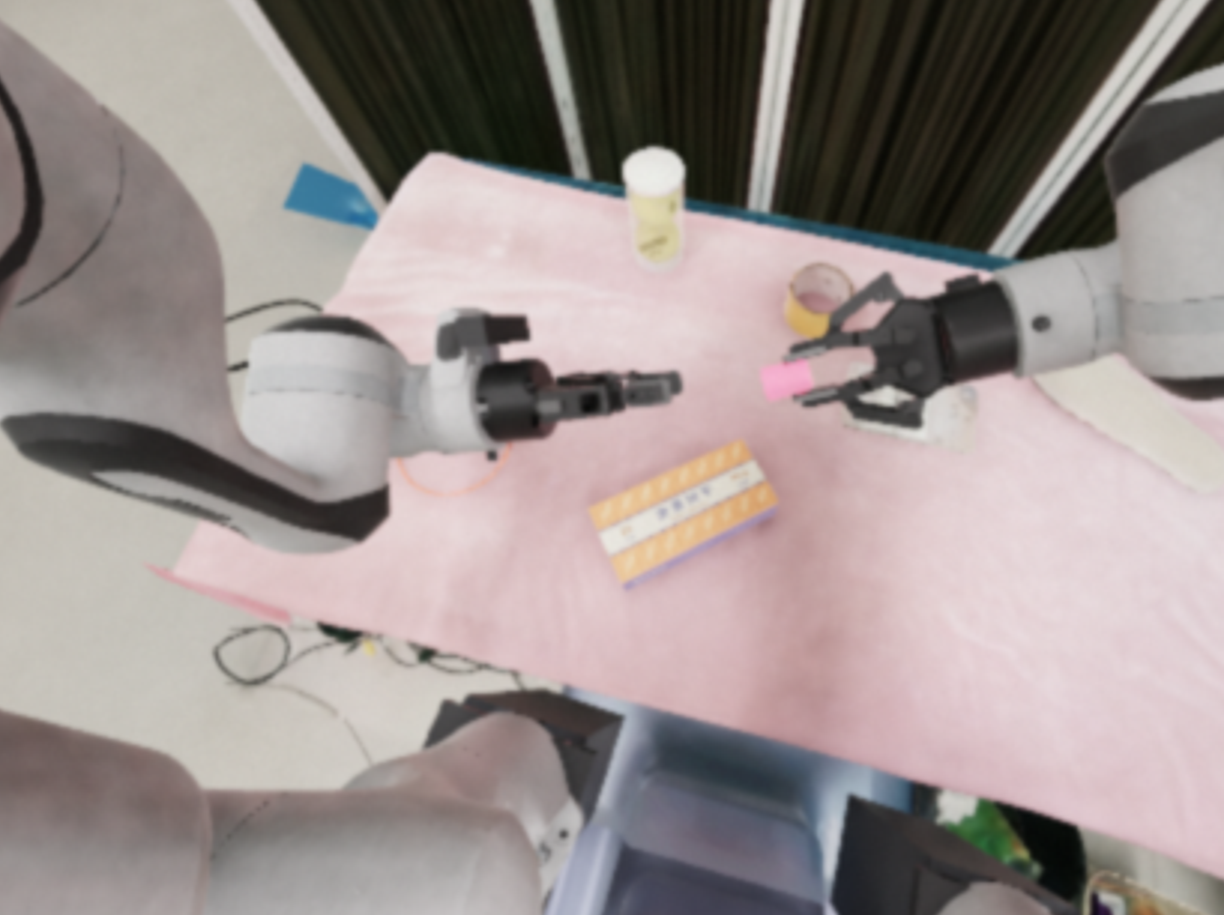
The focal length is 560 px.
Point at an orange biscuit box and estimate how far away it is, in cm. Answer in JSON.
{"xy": [671, 509], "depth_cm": 63.9}
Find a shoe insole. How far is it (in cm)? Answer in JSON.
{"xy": [1165, 432], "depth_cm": 71.9}
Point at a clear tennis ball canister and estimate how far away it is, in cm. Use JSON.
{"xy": [650, 246], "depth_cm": 78.0}
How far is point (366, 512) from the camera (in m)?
0.413
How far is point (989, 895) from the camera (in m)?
0.515
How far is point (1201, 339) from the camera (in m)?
0.313
